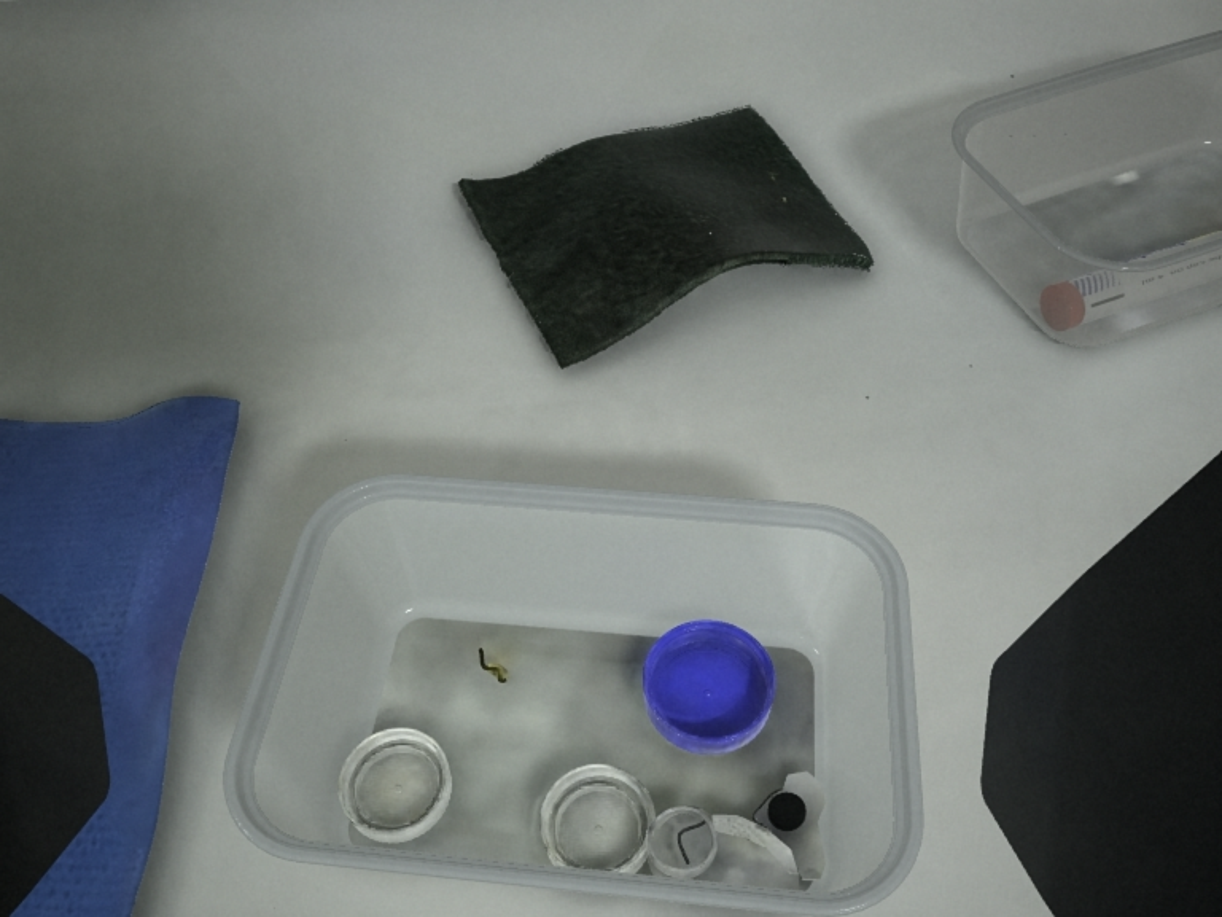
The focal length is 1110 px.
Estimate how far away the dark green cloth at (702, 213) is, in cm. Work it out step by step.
Physical span: about 14.3 cm
Opposite edges: (506, 275), (811, 179)
Span in pixels = sqrt((811 - 506)^2 + (275 - 179)^2) = 320 px
Distance from the camera = focal length * physical span / span in pixels = 1110 * 14.3 / 320 = 49.6 cm
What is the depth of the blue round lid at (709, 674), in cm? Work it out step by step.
Physical span: about 4.1 cm
Opposite edges: (709, 619), (709, 754)
Span in pixels = 754 - 619 = 135 px
Distance from the camera = focal length * physical span / span in pixels = 1110 * 4.1 / 135 = 33.7 cm
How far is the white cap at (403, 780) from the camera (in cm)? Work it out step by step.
Physical span: about 3.2 cm
Opposite edges: (343, 811), (446, 759)
Span in pixels = sqrt((446 - 343)^2 + (811 - 759)^2) = 115 px
Distance from the camera = focal length * physical span / span in pixels = 1110 * 3.2 / 115 = 30.9 cm
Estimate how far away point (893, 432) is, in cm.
40.8
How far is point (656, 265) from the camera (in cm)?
43.7
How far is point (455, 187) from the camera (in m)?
0.503
